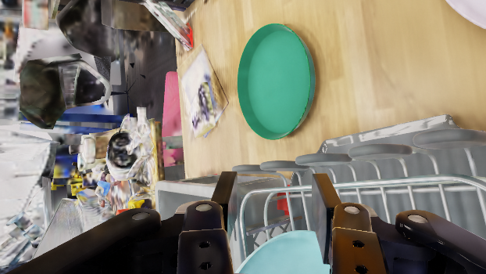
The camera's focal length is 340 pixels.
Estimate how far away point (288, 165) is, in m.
0.356
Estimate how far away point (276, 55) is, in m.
0.551
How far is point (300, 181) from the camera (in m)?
0.439
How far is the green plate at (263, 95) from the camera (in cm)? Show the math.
Actual span ≈ 18.3 cm
Edges: (276, 23), (276, 139)
Span in the image = 139 − 23 = 116 px
Depth = focal length × actual span / span in the image = 340 × 18.3 / 116 = 53.6 cm
